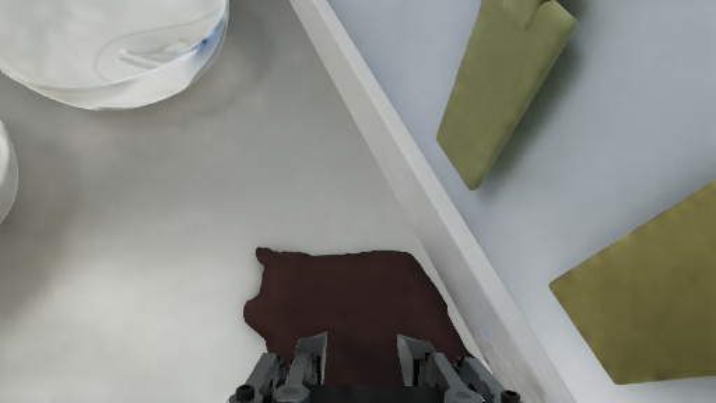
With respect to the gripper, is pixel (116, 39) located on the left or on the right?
left
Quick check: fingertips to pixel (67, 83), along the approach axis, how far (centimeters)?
10.3
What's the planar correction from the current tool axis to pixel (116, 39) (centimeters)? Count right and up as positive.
[-23.1, 24.1]
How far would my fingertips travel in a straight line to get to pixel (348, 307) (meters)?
0.025
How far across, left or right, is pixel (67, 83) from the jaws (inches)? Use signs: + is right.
-9.9
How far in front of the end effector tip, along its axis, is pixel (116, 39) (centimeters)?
13.5
